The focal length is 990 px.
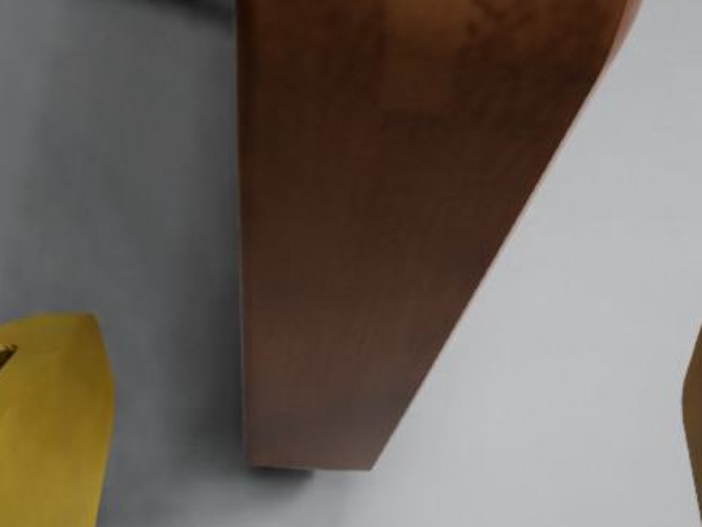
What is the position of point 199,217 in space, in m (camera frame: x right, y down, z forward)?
(-0.025, -0.008, 0.166)

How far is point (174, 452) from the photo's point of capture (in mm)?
150

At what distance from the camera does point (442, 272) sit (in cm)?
7.7

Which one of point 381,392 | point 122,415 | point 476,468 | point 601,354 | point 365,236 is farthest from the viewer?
point 601,354

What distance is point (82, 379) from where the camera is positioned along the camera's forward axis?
93 mm

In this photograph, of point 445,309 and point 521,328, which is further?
point 521,328

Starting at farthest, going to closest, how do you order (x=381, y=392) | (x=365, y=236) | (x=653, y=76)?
(x=653, y=76) → (x=381, y=392) → (x=365, y=236)

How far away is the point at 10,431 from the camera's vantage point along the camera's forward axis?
0.253ft

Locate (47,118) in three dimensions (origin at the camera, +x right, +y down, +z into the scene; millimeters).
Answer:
(-49, -24, 162)

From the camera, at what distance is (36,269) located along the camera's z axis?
0.498 feet

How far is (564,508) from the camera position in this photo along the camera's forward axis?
0.575 feet

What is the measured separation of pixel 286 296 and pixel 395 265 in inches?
0.45

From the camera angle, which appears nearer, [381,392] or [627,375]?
[381,392]

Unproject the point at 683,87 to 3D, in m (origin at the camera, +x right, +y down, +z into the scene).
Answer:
(0.079, -0.042, 0.231)

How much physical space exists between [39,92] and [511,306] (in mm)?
92

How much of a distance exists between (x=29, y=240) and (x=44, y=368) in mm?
75

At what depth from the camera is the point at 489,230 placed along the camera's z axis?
70 mm

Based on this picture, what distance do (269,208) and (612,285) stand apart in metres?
0.144

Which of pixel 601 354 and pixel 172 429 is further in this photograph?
pixel 601 354

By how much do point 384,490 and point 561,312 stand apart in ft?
0.176

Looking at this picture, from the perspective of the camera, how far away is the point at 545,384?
0.601 ft

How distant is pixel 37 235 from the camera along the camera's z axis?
0.505 feet
